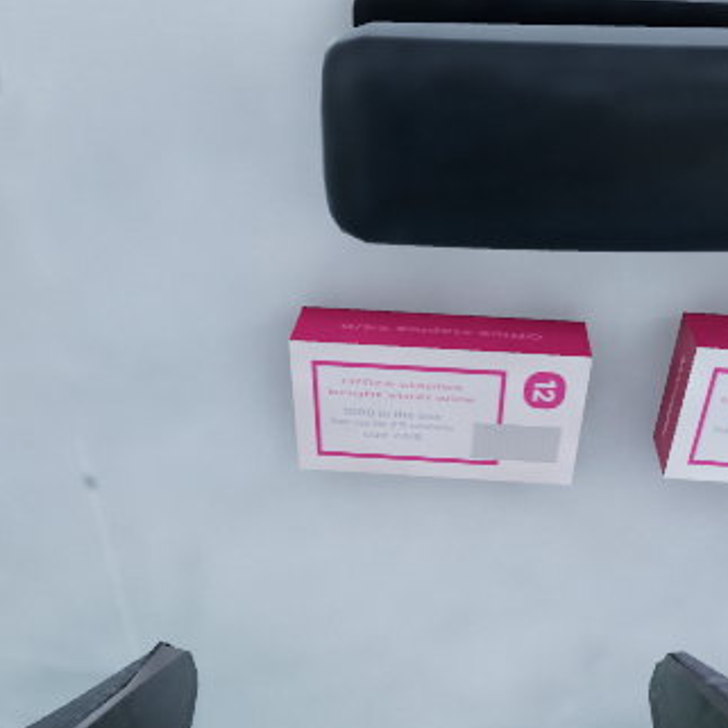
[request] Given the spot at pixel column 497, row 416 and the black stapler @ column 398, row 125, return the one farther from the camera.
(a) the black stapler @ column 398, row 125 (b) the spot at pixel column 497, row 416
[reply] (b) the spot at pixel column 497, row 416
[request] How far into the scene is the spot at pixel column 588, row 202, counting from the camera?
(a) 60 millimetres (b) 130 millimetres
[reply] (b) 130 millimetres
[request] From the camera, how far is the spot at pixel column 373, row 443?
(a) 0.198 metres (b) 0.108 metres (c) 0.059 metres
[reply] (a) 0.198 metres
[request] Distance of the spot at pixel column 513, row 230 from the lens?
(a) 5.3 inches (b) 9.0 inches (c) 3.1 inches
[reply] (a) 5.3 inches
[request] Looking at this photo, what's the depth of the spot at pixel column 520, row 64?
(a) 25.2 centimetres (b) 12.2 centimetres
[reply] (b) 12.2 centimetres
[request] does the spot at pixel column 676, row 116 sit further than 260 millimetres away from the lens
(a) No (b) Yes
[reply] (a) No
